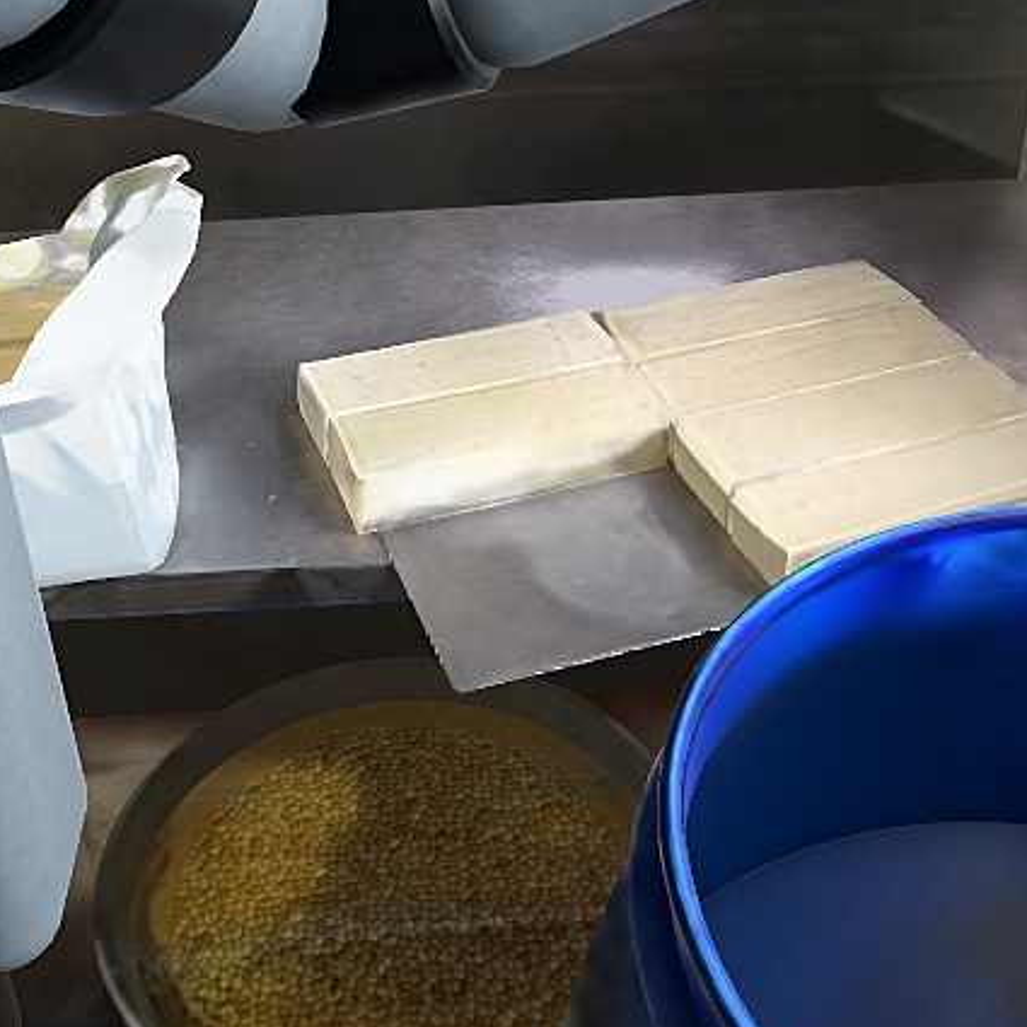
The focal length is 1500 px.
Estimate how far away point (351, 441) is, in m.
0.984
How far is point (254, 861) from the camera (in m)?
1.434
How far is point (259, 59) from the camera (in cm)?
41.5
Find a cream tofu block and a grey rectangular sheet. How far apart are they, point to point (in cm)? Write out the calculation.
Cream tofu block: at (781, 424), depth: about 98.4 cm
Grey rectangular sheet: at (646, 573), depth: about 92.7 cm
Gap in the image plane: about 13.4 cm
Depth gap = 98.4 - 92.7 = 5.7 cm
Distance = sqrt(gap in the image plane^2 + depth gap^2) = sqrt(13.4^2 + 5.7^2) = 14.6 cm
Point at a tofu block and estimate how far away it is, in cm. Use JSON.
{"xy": [747, 308], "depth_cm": 112.1}
